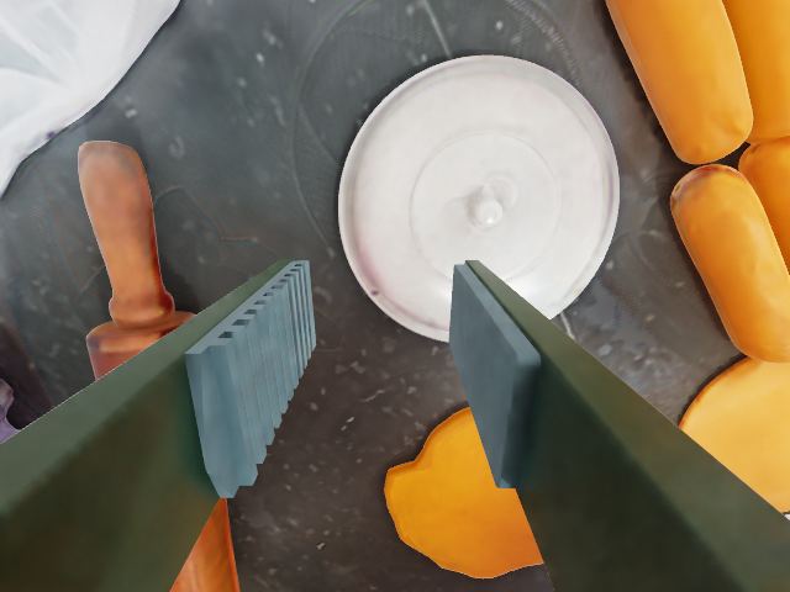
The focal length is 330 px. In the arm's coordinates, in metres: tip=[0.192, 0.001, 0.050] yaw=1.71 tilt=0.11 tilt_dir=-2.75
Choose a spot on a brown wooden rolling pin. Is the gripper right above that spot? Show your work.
Brown wooden rolling pin: pixel (119, 236)
Going straight down, the gripper lands at: (391, 256)
Error right in the image ≈ -0.136 m
Error up in the image ≈ 0.012 m
Image right, in the arm's axes = (cos(yaw), sin(yaw)) = (cos(1.71), sin(1.71)) = (-0.139, 0.990)
Image up, in the arm's axes = (-sin(yaw), cos(yaw)) = (-0.990, -0.139)
Move = error right · image right + error up · image up = -0.136 · (-0.139, 0.990) + 0.012 · (-0.990, -0.139) = (0.007, -0.136) m
Target = tip + move = (0.192, 0.001) + (0.007, -0.136) = (0.199, -0.135) m
Length of the move = √(0.007² + (-0.136)²) = 0.136 m
Lined up (within 0.02 m)? 0.136 ≥ 0.02, so no
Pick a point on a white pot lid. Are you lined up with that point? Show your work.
White pot lid: pixel (541, 162)
Going straight down, the gripper lands at: (391, 256)
Error right in the image ≈ 0.076 m
Error up in the image ≈ 0.049 m
Image right, in the arm's axes = (cos(yaw), sin(yaw)) = (cos(1.71), sin(1.71)) = (-0.139, 0.990)
Image up, in the arm's axes = (-sin(yaw), cos(yaw)) = (-0.990, -0.139)
Move = error right · image right + error up · image up = 0.076 · (-0.139, 0.990) + 0.049 · (-0.990, -0.139) = (-0.059, 0.068) m
Target = tip + move = (0.192, 0.001) + (-0.059, 0.068) = (0.133, 0.069) m
Length of the move = √((-0.059)² + 0.068²) = 0.090 m
Lined up (within 0.02 m)? 0.090 ≥ 0.02, so no
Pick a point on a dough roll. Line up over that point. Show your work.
Dough roll: pixel (730, 220)
Going straight down, the gripper lands at: (391, 256)
Error right in the image ≈ 0.171 m
Error up in the image ≈ 0.020 m
Image right, in the arm's axes = (cos(yaw), sin(yaw)) = (cos(1.71), sin(1.71)) = (-0.139, 0.990)
Image up, in the arm's axes = (-sin(yaw), cos(yaw)) = (-0.990, -0.139)
Move = error right · image right + error up · image up = 0.171 · (-0.139, 0.990) + 0.020 · (-0.990, -0.139) = (-0.044, 0.167) m
Target = tip + move = (0.192, 0.001) + (-0.044, 0.167) = (0.148, 0.168) m
Length of the move = √((-0.044)² + 0.167²) = 0.173 m
Lined up to begin with (within 0.02 m)? 0.173 ≥ 0.02, so no
